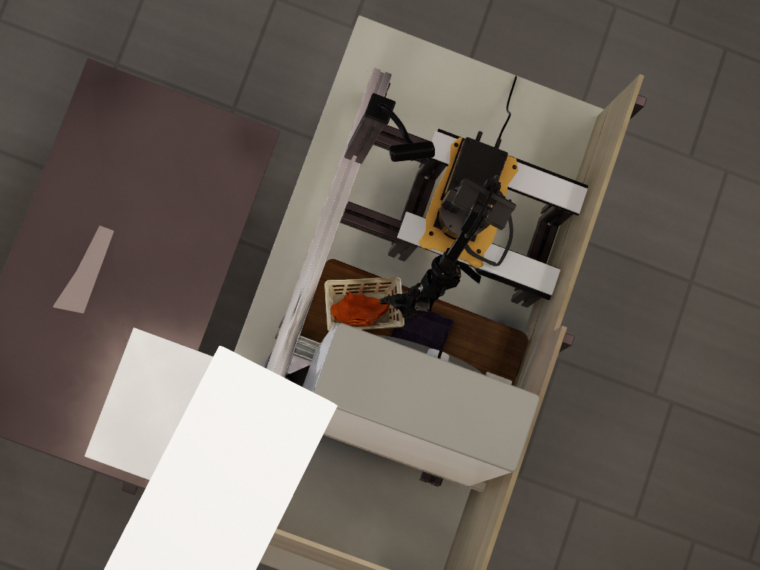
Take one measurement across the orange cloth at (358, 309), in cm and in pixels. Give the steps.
True size: about 10.5 cm
Opposite edges: (331, 305), (384, 314)
Size in the image = sqrt((384 - 331)^2 + (314 - 305)^2) = 54 px
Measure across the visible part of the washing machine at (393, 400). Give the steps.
True size: about 42.8 cm
Opposite edges: (308, 369), (523, 448)
Size in the image = sqrt((523 - 308)^2 + (448 - 369)^2) = 229 px
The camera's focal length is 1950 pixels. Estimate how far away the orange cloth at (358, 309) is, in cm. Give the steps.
Depth = focal length * true size / size in the image = 1950 * 10.5 / 54 = 379.2 cm
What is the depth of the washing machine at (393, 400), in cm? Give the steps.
Depth = focal length * true size / size in the image = 1950 * 42.8 / 229 = 364.5 cm
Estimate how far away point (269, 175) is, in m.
4.77
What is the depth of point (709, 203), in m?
4.92
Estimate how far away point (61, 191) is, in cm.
395.2
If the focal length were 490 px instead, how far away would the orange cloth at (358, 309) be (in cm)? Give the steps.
Depth = focal length * true size / size in the image = 490 * 10.5 / 54 = 95.3 cm
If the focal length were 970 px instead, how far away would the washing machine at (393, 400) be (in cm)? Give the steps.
Depth = focal length * true size / size in the image = 970 * 42.8 / 229 = 181.3 cm
